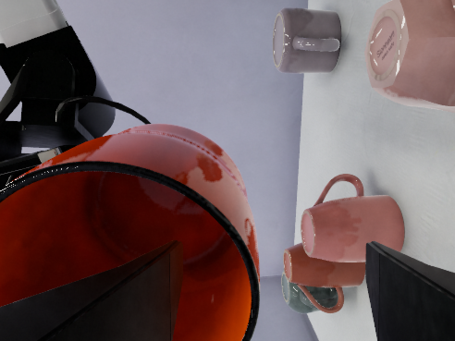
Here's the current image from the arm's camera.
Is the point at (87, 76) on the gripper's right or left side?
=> left
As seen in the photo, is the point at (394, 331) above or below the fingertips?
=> Below.
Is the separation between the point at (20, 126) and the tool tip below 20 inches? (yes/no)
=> Yes.
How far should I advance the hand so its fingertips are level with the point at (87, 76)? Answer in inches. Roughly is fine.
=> 7
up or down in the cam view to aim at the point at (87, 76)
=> up
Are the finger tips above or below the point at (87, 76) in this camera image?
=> Below.
